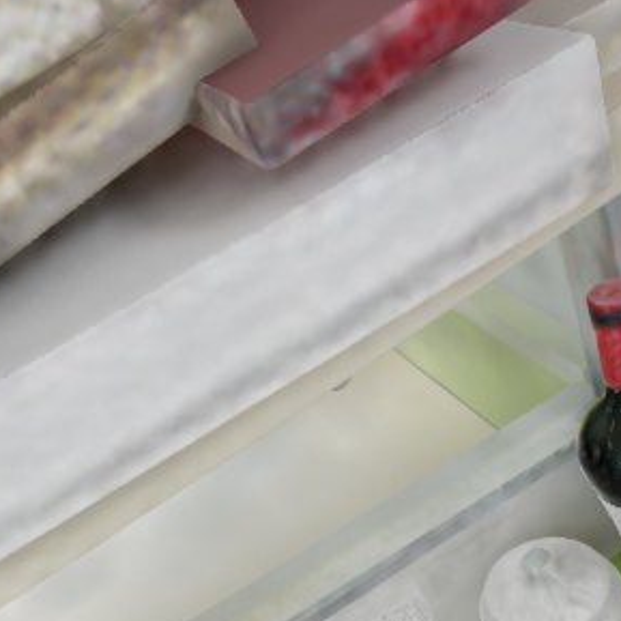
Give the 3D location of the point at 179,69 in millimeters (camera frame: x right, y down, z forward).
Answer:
(-31, -55, 229)

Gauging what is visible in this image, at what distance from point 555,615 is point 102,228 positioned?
1.399ft

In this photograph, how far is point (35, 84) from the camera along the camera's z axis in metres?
0.225

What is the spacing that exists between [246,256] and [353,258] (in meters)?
0.027

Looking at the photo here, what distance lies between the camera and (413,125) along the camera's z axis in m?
0.231

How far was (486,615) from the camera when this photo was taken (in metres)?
0.598

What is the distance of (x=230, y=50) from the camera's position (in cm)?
23.2

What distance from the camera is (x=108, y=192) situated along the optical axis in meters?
0.272

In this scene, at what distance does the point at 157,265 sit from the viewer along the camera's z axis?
0.220m

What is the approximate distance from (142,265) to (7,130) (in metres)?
0.042

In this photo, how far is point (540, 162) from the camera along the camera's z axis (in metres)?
0.242

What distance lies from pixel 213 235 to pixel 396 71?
0.053 metres

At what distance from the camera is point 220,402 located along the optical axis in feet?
0.743

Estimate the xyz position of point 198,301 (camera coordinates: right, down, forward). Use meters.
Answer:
(-0.025, -0.002, 0.215)

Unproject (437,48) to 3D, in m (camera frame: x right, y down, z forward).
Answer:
(0.027, -0.056, 0.218)

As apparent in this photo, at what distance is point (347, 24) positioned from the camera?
218 mm
